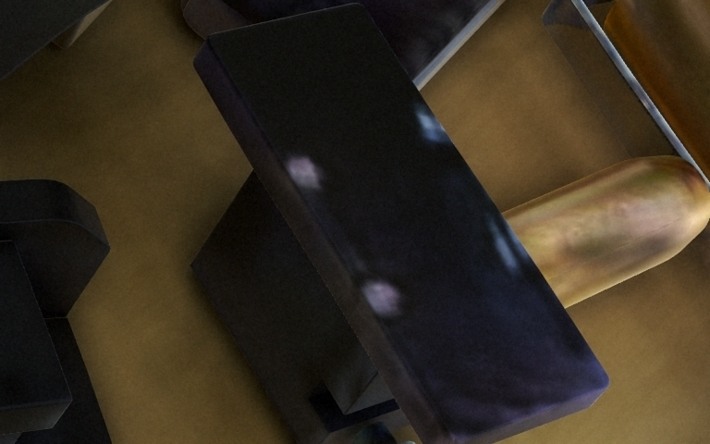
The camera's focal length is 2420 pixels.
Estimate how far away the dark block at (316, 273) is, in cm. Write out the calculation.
True size ≈ 6.2 cm
Edge pixels: (229, 330), (473, 173)
Size in pixels = √((473 - 229)² + (330 - 173)²) = 290 px
Distance = focal length · true size / size in pixels = 2420 · 6.2 / 290 = 51.7 cm
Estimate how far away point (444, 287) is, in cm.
49.3
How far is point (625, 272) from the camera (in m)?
0.56
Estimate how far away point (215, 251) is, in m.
0.52
